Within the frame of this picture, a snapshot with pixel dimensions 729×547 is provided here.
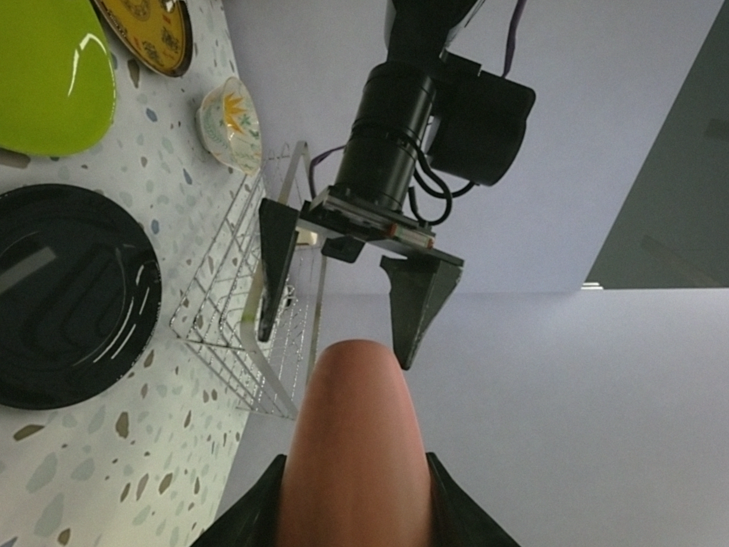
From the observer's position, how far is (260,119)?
1.910 feet

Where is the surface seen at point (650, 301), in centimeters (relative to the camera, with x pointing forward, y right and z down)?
(78.9, 76.2, 7.4)

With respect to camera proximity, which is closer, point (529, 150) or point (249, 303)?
point (249, 303)

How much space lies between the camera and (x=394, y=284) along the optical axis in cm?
24.3

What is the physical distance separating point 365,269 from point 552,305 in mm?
504

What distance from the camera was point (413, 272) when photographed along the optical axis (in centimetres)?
22.6

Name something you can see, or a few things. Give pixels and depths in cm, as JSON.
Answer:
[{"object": "white bowl", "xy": [237, 122], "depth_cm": 43.9}, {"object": "dish rack", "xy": [255, 356], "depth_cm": 29.1}]

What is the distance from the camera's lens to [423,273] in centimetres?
20.9

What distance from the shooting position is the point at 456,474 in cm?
47.3

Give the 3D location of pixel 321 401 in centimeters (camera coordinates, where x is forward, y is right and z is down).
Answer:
(15.0, -2.2, 6.5)

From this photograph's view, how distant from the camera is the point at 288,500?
124 mm

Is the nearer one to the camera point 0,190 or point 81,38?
point 0,190

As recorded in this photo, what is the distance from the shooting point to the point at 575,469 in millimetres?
475

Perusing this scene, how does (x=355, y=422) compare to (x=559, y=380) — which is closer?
(x=355, y=422)

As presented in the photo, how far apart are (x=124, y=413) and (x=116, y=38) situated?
0.34 metres

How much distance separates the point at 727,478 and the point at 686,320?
0.41 metres

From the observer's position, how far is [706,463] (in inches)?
18.86

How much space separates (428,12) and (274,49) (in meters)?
0.46
